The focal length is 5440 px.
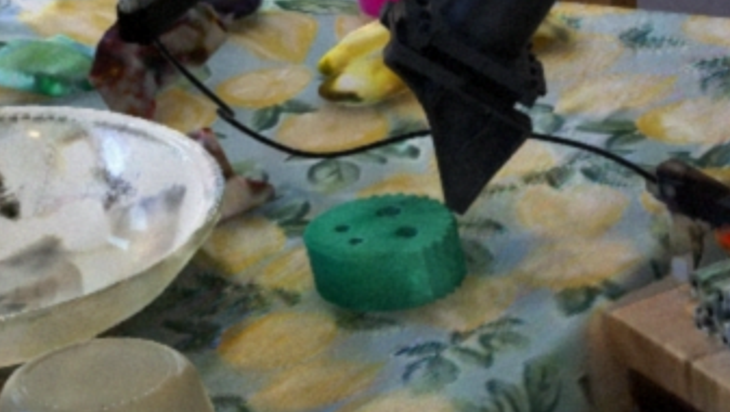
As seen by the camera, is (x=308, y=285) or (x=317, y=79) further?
(x=317, y=79)

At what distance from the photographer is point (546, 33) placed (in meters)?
3.722

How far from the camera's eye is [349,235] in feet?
11.104

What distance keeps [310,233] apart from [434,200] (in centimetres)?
8.3

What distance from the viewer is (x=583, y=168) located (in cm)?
353.4

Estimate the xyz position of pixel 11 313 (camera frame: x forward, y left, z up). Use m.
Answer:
(3.397, 0.221, -0.067)

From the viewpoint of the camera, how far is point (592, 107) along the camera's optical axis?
3.623 meters

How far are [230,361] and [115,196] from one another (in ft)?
0.699

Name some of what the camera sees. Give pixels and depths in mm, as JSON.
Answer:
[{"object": "green cylinder", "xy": [410, 263], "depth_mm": 3353}]

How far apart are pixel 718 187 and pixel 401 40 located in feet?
0.742

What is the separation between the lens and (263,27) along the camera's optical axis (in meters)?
3.811

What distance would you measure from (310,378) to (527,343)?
133 millimetres

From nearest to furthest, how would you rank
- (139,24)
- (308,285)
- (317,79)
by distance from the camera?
1. (139,24)
2. (308,285)
3. (317,79)

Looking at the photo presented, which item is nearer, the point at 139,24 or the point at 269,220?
the point at 139,24

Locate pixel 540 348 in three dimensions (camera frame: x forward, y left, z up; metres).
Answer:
(3.295, -0.106, -0.086)

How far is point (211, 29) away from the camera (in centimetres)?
370.0

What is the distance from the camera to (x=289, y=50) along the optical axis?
3766mm

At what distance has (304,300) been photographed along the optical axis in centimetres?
339.3
